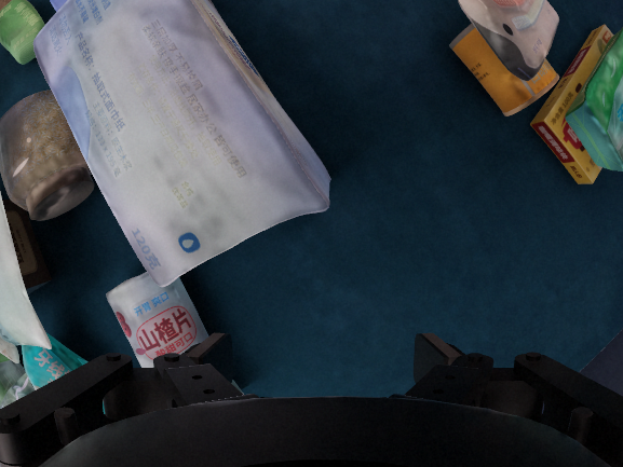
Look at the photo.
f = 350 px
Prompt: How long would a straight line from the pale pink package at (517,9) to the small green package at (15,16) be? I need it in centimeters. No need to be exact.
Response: 42

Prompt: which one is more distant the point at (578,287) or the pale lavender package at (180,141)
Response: point at (578,287)

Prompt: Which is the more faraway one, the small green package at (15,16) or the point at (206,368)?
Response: small green package at (15,16)

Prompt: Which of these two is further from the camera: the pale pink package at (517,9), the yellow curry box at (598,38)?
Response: yellow curry box

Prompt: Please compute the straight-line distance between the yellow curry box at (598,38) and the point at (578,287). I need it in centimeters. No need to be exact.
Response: 24

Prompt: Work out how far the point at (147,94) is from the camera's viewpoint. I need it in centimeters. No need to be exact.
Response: 15

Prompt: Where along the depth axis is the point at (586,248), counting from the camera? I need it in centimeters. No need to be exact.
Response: 26

